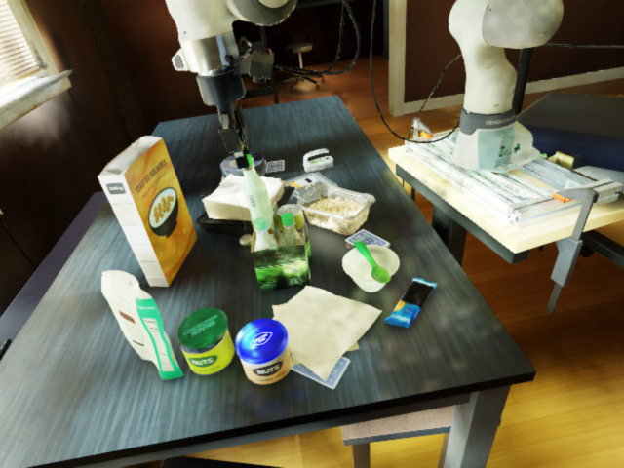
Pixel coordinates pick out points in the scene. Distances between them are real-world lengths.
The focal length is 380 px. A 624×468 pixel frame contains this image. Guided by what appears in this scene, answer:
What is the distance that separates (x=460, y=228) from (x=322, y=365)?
2.084 ft

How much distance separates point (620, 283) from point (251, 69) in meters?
1.91

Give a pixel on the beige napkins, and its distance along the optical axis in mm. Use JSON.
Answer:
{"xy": [325, 322], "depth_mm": 725}

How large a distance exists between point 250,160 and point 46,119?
1.78 m

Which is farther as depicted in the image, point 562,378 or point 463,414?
point 562,378

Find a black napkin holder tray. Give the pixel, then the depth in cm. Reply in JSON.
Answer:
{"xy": [208, 223], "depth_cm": 101.4}

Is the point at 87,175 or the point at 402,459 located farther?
the point at 87,175

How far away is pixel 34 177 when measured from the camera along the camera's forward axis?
1.75m

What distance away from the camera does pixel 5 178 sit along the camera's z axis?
5.119 ft

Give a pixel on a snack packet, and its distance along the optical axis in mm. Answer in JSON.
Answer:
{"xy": [413, 301], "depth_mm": 737}

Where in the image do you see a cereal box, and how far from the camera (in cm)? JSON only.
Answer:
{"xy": [146, 211], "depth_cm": 80.0}

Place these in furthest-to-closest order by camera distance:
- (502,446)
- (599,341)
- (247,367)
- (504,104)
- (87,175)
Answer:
(87,175) > (599,341) > (502,446) > (504,104) > (247,367)

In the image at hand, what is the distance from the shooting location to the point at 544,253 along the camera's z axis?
1.91 m

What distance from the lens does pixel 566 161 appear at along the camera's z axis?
1.00 m

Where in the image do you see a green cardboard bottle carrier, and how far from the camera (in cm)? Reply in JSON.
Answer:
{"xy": [272, 266], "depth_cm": 79.2}

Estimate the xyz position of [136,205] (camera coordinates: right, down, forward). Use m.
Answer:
(-0.354, -0.058, 0.759)

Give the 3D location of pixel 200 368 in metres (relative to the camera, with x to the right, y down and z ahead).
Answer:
(-0.194, 0.233, 0.656)

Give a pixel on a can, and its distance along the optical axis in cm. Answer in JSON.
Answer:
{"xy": [211, 361], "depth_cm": 65.0}

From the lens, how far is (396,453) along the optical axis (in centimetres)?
121.8

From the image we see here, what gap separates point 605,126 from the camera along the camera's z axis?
3.309ft

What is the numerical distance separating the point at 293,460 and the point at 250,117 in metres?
1.50

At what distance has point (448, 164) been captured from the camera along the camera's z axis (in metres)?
1.06

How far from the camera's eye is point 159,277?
34.14 inches
